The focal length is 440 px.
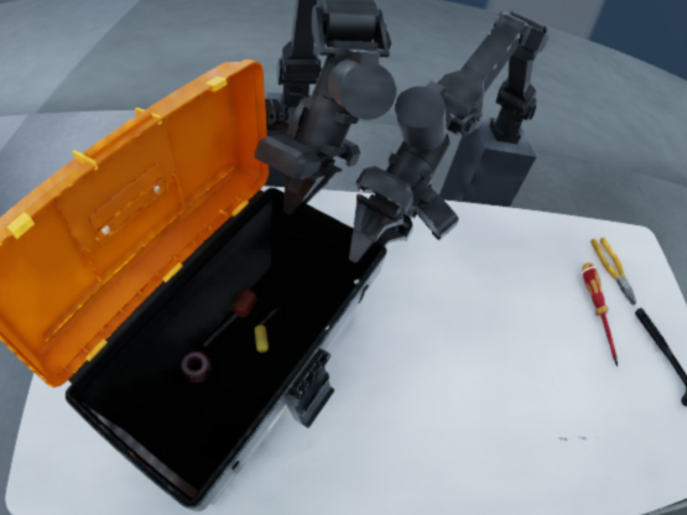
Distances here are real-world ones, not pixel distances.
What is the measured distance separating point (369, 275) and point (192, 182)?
0.757 feet

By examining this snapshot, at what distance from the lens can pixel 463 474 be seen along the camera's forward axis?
507 millimetres

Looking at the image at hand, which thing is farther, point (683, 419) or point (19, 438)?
point (683, 419)

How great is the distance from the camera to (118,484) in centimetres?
43.4

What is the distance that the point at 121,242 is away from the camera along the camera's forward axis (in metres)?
0.416

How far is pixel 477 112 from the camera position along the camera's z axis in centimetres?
53.8

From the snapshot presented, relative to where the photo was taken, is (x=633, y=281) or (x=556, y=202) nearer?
(x=633, y=281)

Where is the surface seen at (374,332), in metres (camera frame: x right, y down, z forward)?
(0.045, 0.107, 0.620)

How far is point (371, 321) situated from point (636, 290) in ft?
1.856

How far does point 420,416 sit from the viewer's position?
55.1 cm

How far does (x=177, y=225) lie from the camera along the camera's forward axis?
0.485 meters

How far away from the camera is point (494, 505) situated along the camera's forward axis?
484mm

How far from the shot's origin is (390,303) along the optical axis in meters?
0.654

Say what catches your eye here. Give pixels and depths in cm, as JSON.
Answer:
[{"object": "toolbox", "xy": [134, 228], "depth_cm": 42.5}]

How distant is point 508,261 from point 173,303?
0.557 metres

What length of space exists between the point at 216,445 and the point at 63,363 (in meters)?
0.213

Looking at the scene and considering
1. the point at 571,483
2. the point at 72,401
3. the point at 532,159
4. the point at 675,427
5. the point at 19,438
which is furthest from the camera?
the point at 532,159

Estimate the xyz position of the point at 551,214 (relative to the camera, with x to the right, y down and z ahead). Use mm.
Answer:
(432, -89, 838)
